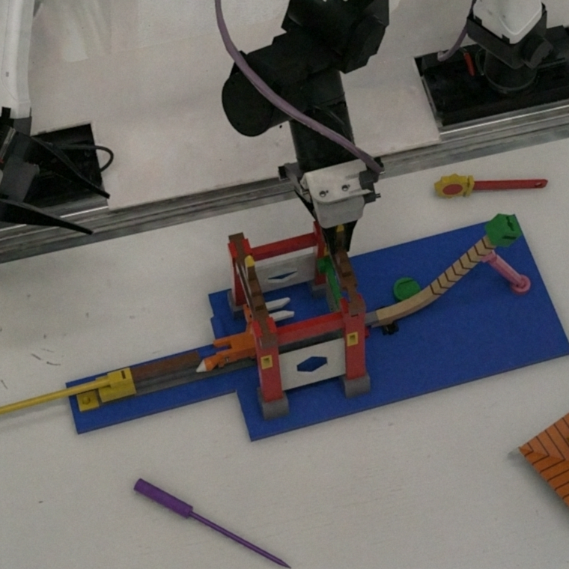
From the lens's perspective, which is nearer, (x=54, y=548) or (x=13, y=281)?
(x=54, y=548)

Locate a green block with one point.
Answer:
[506, 230]

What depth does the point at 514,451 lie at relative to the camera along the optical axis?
1.56 m

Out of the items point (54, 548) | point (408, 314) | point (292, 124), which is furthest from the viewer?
point (408, 314)

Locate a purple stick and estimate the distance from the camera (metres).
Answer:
(141, 484), 1.568 metres

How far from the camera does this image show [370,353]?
1.64 metres

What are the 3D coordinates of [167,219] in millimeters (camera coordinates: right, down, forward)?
(-140, -77, 1761)

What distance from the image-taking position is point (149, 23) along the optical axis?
1873 millimetres

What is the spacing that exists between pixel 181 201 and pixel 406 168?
0.28 metres

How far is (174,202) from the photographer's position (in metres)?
1.78

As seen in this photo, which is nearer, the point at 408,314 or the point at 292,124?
the point at 292,124

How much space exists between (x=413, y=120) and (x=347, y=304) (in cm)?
38.9

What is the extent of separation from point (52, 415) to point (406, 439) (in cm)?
38.9

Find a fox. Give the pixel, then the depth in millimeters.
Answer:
[238,350], 1593 millimeters

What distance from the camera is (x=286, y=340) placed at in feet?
4.92

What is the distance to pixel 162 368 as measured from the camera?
5.212ft

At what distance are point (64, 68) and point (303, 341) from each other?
0.49m

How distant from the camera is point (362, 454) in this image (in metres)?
1.60

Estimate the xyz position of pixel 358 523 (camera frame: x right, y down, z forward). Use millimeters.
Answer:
(78, 252, 1559)

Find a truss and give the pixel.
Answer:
(339, 264)

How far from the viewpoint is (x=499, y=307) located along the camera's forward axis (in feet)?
5.46
